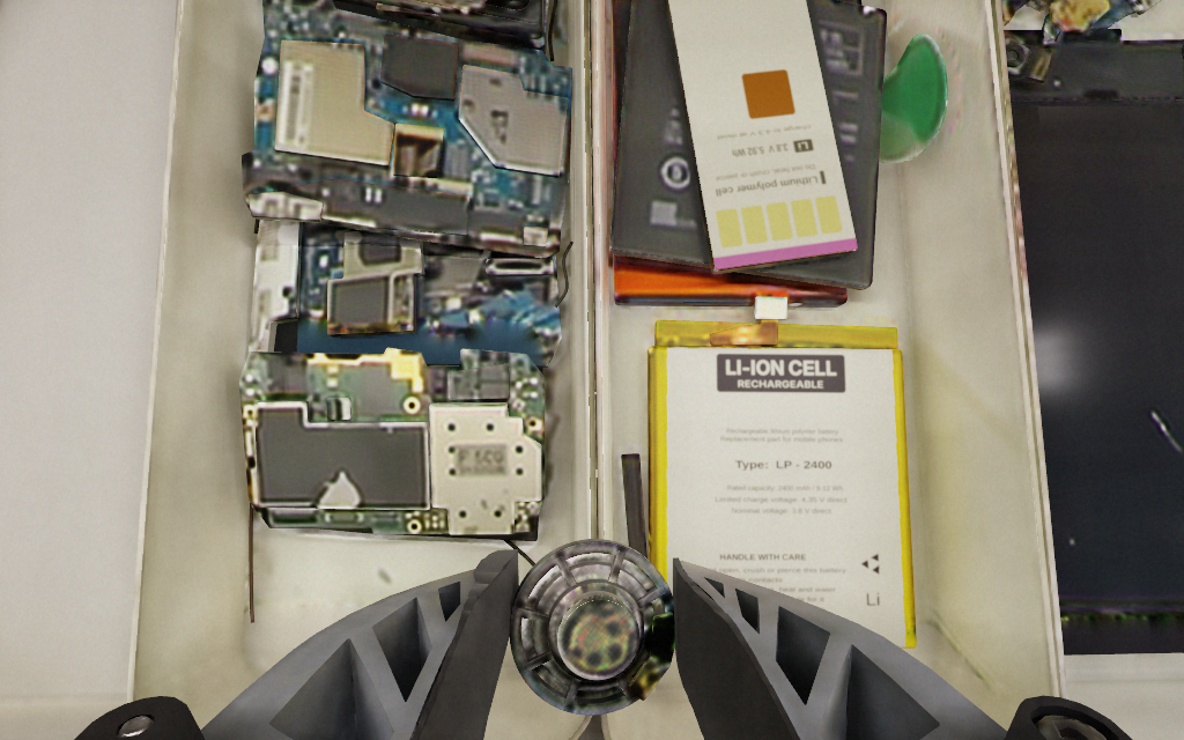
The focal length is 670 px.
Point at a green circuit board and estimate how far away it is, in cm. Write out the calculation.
Location: (363, 413)
Opposite edges: (244, 441), (544, 441)
Size in pixels = 544 − 244 = 300 px
True size ≈ 6.8 cm
Distance = focal length × true size ÷ size in pixels = 670 × 6.8 ÷ 300 = 15.2 cm
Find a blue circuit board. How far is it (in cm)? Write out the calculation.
Location: (397, 110)
Opposite edges: (254, 104), (571, 147)
Size in pixels = √((571 − 254)² + (147 − 104)²) = 320 px
True size ≈ 7.2 cm
Distance = focal length × true size ÷ size in pixels = 670 × 7.2 ÷ 320 = 15.1 cm
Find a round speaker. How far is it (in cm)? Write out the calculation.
Location: (607, 627)
Opposite edges: (592, 538), (592, 715)
Size in pixels = 715 − 538 = 177 px
True size ≈ 2.9 cm
Distance = focal length × true size ÷ size in pixels = 670 × 2.9 ÷ 177 = 11.0 cm
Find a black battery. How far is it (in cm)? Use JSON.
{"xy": [645, 149], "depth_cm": 16.7}
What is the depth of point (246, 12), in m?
0.17
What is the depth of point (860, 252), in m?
0.17
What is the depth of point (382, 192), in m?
0.15
